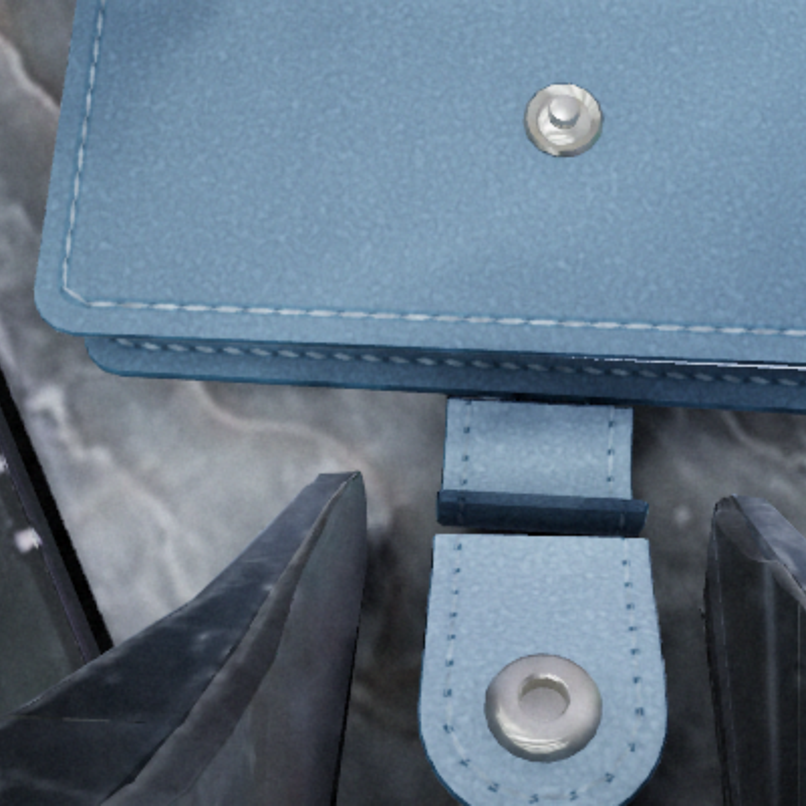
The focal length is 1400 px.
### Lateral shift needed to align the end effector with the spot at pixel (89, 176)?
4.6 centimetres left

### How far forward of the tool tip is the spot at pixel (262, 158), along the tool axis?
2.7 centimetres

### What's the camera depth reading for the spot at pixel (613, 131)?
14.6 centimetres

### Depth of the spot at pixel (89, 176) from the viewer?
14.4 centimetres

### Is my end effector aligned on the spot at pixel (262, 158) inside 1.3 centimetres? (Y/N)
N

